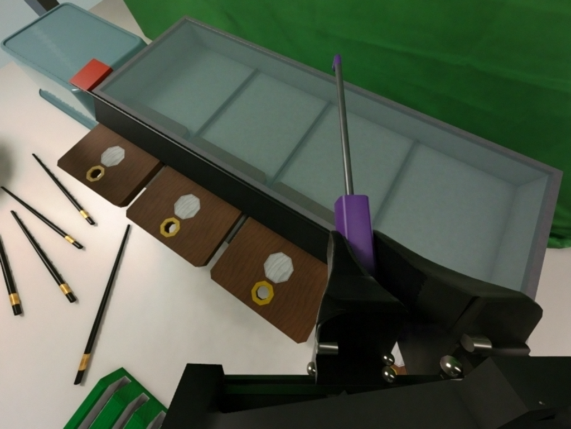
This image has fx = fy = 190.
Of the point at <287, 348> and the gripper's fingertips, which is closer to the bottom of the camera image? The point at <287, 348>.
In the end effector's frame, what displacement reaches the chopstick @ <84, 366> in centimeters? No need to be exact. Left 34 cm; down 25 cm; forward 4 cm.
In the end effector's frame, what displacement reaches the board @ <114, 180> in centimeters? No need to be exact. Left 26 cm; up 0 cm; forward 13 cm.
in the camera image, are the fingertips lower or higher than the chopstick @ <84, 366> Higher.
